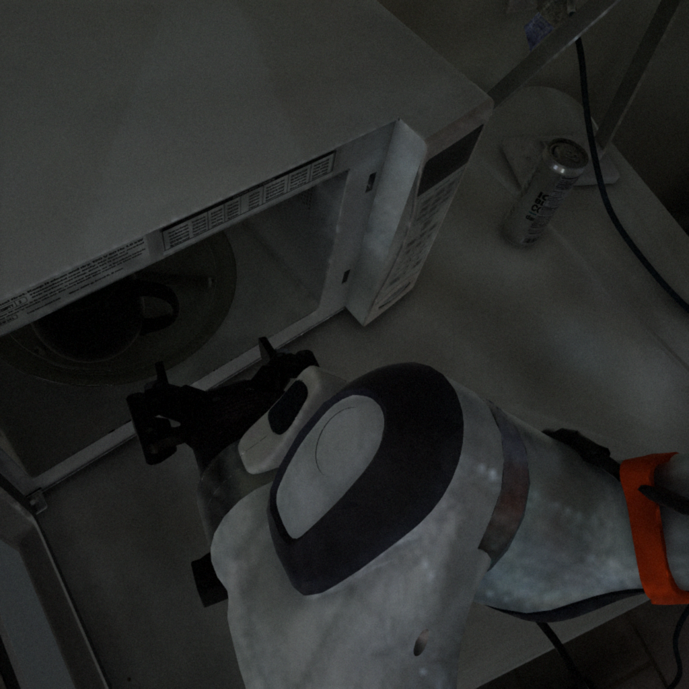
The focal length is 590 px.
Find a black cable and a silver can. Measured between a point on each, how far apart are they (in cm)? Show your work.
Black cable: at (594, 158), depth ~ 84.8 cm
Silver can: at (551, 169), depth ~ 74.8 cm
Offset in the image plane ~ 10.7 cm
Depth offset = 84.8 - 74.8 = 10.0 cm
Total distance = sqrt(offset in the image plane**2 + depth offset**2) = sqrt(10.7**2 + 10.0**2) = 14.6 cm
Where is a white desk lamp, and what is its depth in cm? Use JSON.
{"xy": [643, 63], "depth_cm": 81.8}
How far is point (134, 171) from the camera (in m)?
0.42
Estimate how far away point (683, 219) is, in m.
1.97
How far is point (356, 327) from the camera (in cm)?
75.5
